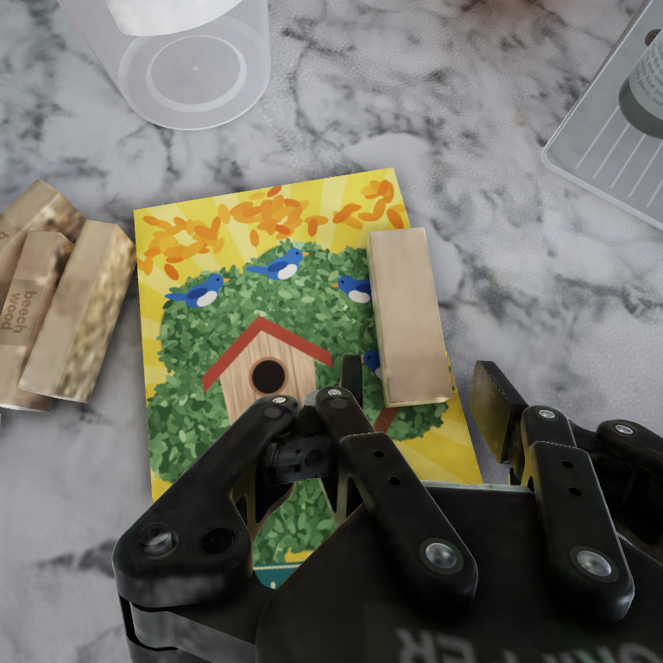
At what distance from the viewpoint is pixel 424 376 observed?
0.530 ft

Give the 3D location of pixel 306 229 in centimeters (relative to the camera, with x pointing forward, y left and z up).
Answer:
(19.9, 1.2, 4.9)

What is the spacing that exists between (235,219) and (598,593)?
0.614 ft

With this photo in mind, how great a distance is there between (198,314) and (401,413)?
0.323 feet

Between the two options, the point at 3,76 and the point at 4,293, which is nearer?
the point at 4,293

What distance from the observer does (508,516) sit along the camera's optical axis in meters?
0.086

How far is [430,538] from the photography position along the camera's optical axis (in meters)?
0.071

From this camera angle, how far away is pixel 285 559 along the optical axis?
157mm

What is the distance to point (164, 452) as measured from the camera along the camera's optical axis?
168 millimetres

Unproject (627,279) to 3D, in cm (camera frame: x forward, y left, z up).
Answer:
(20.2, -14.3, 2.5)

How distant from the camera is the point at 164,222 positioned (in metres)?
0.200

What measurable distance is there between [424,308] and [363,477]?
98 mm

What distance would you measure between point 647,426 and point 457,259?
109 millimetres

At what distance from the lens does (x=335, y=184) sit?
0.679 feet

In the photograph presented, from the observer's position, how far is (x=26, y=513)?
169 millimetres

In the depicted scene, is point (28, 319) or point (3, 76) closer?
point (28, 319)
